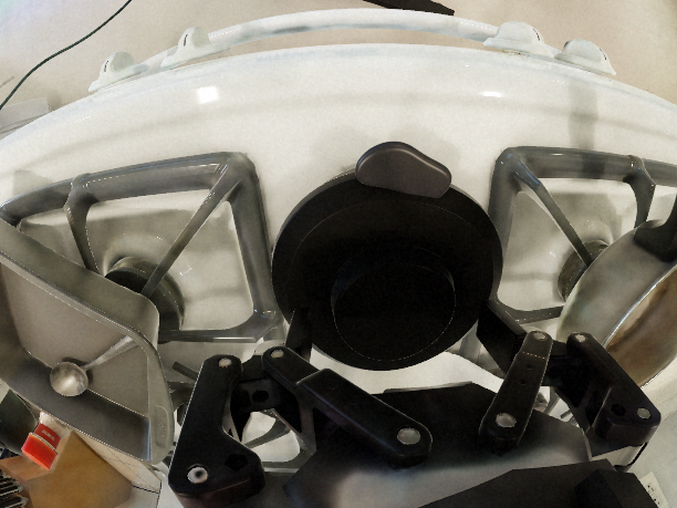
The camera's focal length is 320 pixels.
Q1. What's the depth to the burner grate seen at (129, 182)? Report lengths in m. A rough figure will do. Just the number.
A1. 0.17

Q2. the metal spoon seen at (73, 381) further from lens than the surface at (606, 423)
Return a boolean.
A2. True

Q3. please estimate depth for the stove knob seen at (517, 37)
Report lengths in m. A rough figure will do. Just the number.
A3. 0.18

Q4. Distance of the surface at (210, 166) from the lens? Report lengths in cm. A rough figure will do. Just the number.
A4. 17

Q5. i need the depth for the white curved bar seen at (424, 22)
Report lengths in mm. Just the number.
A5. 251

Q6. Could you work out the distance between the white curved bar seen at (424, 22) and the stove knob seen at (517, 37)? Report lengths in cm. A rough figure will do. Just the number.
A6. 10

